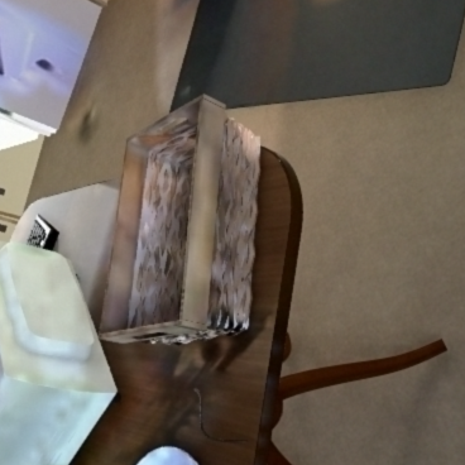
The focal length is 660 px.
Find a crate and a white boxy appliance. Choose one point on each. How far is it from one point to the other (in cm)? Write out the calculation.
Crate: at (157, 259), depth: about 100.2 cm
White boxy appliance: at (41, 351), depth: about 101.5 cm
Difference in the image plane: about 22.9 cm
Depth difference = 101.5 - 100.2 = 1.3 cm
Straight-line distance = sqrt(difference in the image plane^2 + depth difference^2) = sqrt(22.9^2 + 1.3^2) = 22.9 cm
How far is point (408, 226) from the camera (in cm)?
169.4
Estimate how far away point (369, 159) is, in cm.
185.2
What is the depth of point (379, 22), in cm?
194.9
